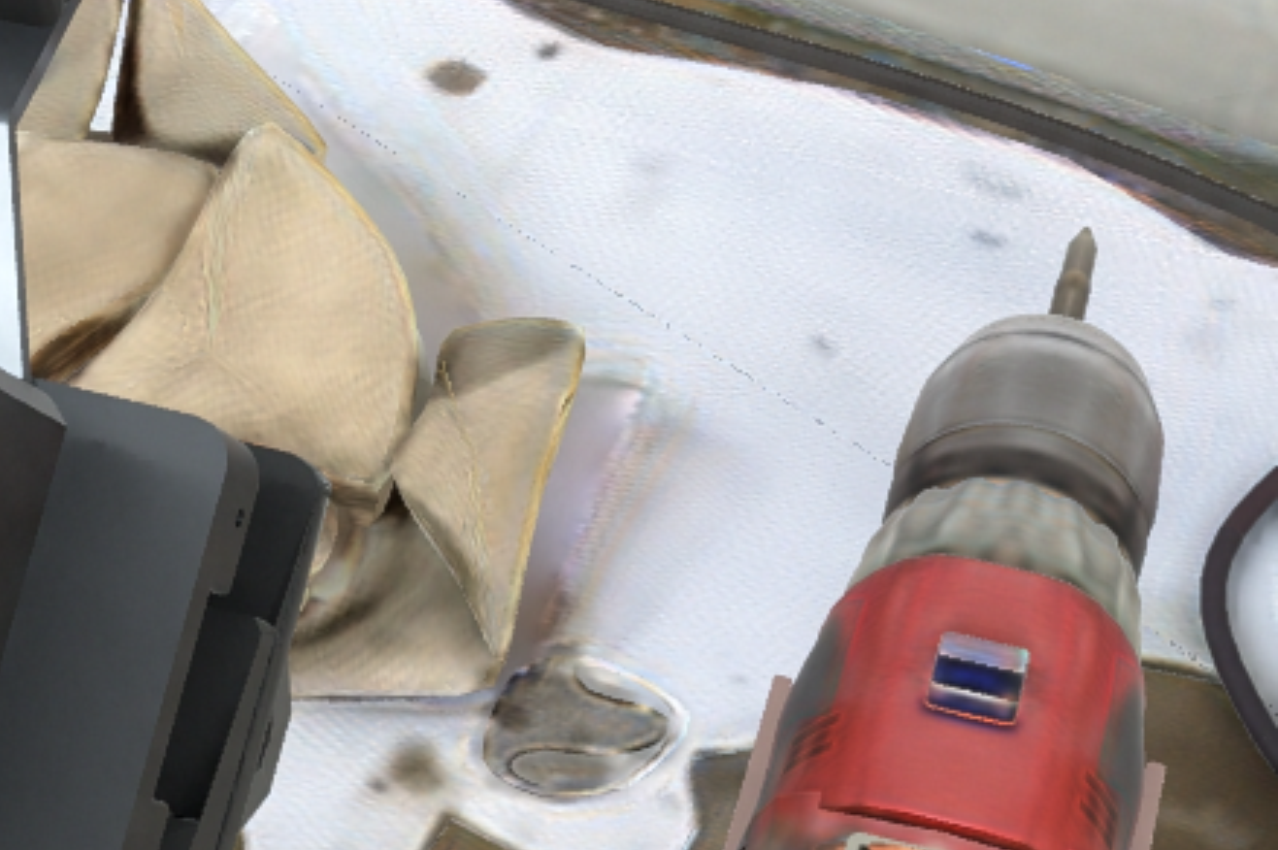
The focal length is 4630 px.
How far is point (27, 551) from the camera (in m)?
0.539
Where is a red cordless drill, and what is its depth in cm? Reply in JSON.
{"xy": [1005, 822], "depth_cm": 68.8}
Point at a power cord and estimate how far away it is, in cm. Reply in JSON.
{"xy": [1259, 711], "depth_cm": 102.8}
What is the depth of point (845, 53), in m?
1.186
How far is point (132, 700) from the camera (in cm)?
55.5
